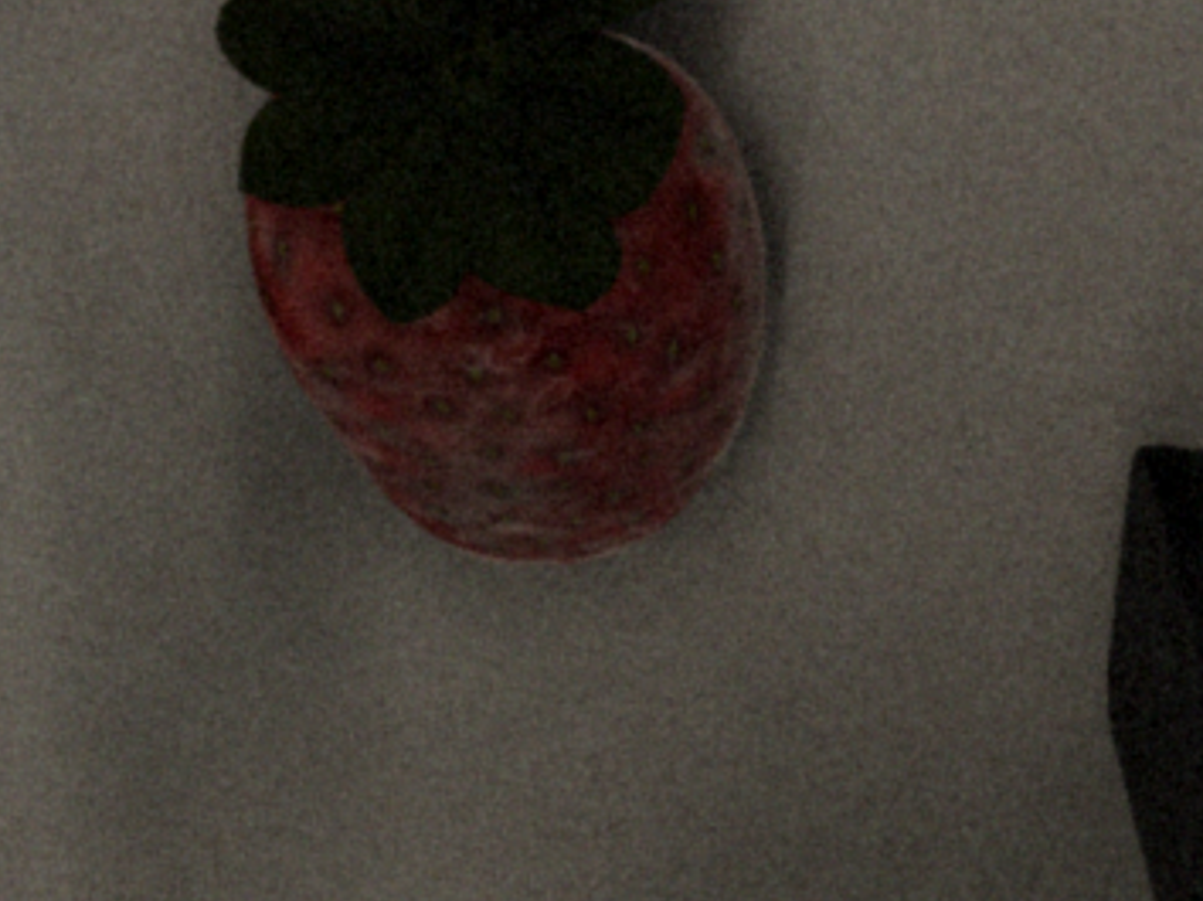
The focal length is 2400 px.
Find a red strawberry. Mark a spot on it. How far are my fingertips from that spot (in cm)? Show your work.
Where the fingertips would meet: pixel (526, 500), depth: about 16.1 cm
Red strawberry: pixel (518, 368), depth: about 19.3 cm
Ahead = object depth - fingertip depth = 19.3 - 16.1 = 3.2 cm
Right of the fingertips: about -0.3 cm
Down from the fingertips: about -0.8 cm
Straight-line distance = sqrt(ahead^2 + right^2 + down^2) = sqrt(3.2^2 + (-0.3)^2 + (-0.8)^2) = 3.3 cm
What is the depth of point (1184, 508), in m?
0.140
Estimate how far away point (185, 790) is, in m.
0.252
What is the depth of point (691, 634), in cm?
24.2
